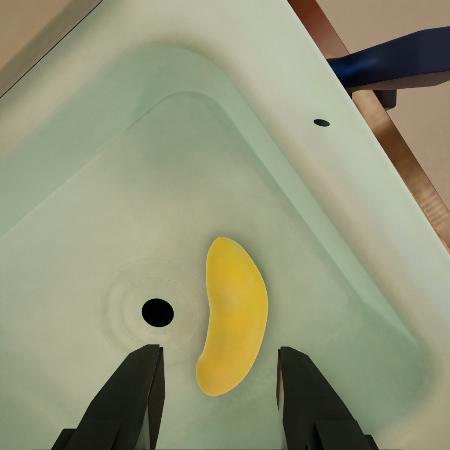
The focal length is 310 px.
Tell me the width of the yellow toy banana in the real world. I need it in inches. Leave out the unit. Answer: 1.1
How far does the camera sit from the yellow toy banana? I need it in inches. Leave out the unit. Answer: 5.4
